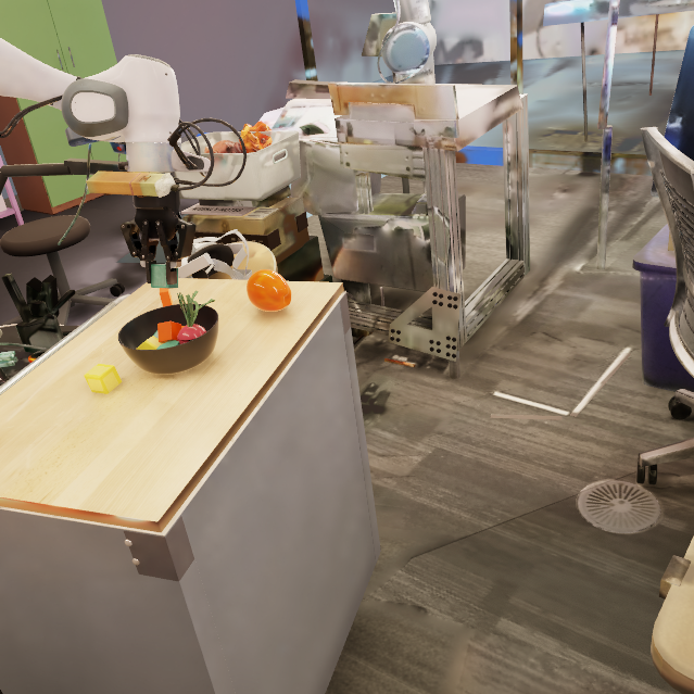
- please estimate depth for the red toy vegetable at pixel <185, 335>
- 1.226 metres.
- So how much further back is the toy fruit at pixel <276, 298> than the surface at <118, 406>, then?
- 0.194 metres.
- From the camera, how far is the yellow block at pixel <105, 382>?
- 1.195 metres.
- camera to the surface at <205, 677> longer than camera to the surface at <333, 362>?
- No.
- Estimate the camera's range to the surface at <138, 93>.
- 1.125 metres.
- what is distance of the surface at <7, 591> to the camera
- 1.103 metres.
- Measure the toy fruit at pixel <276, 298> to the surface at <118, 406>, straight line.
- 0.353 metres.
